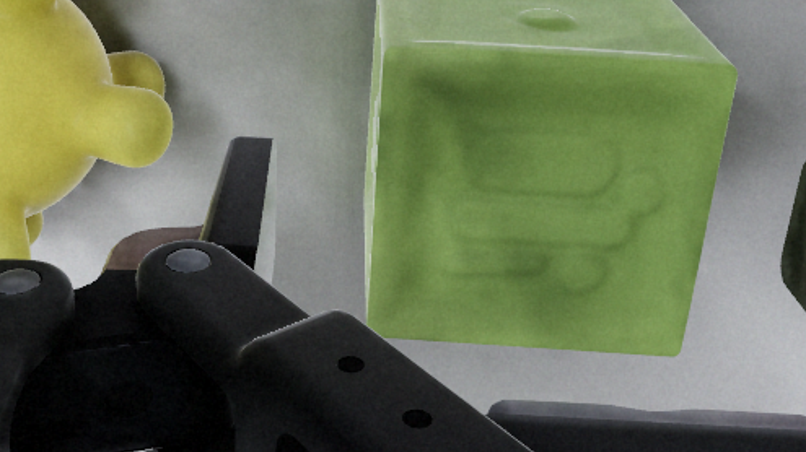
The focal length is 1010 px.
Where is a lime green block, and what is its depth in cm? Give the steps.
Pixel: (520, 142)
Endpoints: (366, 147), (717, 170)
Size in pixels = sqrt((717 - 366)**2 + (170 - 147)**2) = 352 px
True size ~ 5.5 cm
Depth = focal length * true size / size in pixels = 1010 * 5.5 / 352 = 15.8 cm
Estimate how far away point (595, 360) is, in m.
0.239
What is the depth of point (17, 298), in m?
0.106
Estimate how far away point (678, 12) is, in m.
0.179
